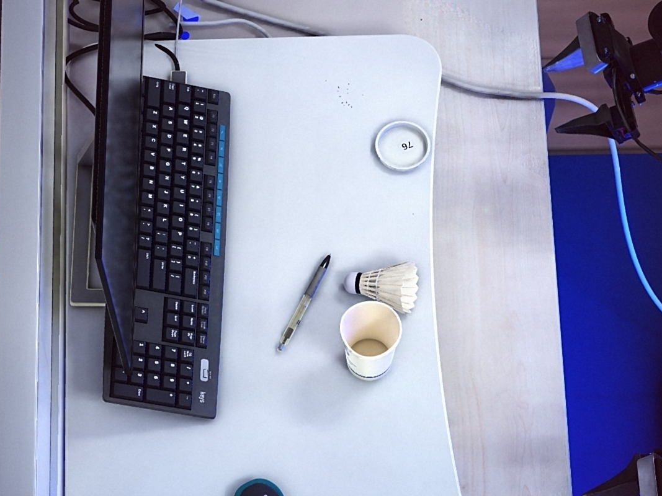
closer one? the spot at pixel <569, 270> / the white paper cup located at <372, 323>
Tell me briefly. The closer one is the white paper cup located at <372, 323>.
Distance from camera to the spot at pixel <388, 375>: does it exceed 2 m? Yes.
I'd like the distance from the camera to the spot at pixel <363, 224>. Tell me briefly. Roughly 3.41 m from the viewpoint.
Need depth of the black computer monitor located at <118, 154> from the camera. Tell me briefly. The depth is 3.12 m.
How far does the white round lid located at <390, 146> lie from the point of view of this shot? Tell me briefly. Roughly 3.46 m from the viewpoint.
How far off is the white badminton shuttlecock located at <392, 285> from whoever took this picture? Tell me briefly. The camera is 3.32 m from the white badminton shuttlecock located at <392, 285>.
